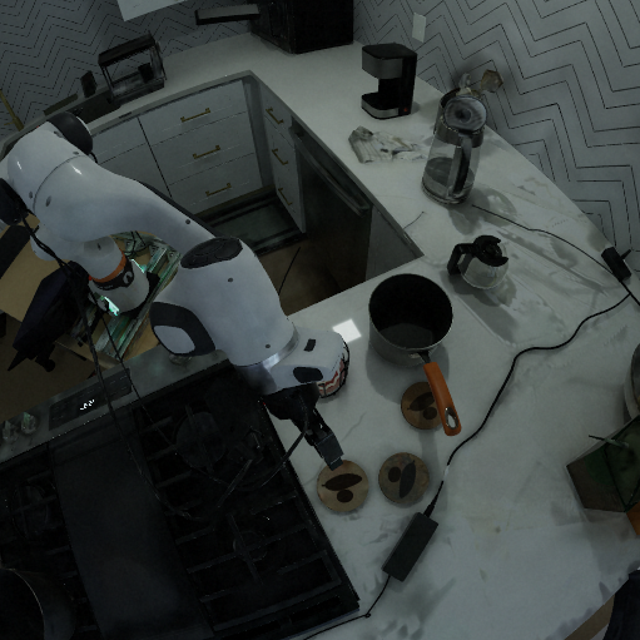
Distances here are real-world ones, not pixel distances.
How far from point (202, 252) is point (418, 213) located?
767 mm

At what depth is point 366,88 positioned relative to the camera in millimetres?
1379

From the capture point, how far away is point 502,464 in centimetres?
67.1

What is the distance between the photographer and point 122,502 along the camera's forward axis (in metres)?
0.622

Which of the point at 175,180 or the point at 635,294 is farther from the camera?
the point at 175,180

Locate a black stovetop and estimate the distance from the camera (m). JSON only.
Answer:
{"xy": [253, 546], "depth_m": 0.584}

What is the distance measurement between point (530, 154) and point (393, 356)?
0.968 m

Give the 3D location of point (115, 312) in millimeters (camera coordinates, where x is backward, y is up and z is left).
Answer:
(-1020, 29, 602)

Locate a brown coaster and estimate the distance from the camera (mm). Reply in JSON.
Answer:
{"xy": [411, 481], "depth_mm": 657}

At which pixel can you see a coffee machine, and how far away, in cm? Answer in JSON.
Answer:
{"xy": [391, 99], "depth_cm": 124.4}

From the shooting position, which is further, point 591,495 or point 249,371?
point 591,495

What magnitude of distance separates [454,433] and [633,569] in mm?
616

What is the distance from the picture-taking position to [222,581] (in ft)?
1.938

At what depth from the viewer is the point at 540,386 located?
2.453 feet

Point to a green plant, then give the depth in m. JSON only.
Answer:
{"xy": [606, 465], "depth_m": 0.513}

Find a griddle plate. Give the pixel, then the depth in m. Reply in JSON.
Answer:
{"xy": [127, 605], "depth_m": 0.516}

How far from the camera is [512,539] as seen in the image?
59.4 centimetres

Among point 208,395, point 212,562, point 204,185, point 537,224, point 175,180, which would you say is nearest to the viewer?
point 208,395

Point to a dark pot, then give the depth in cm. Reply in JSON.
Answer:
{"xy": [415, 321], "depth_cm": 83.2}

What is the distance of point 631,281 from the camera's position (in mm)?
887

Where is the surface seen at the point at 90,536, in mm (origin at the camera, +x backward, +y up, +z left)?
(-582, -432, 460)

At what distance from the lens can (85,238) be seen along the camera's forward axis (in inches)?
17.20

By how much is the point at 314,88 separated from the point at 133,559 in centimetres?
167.1
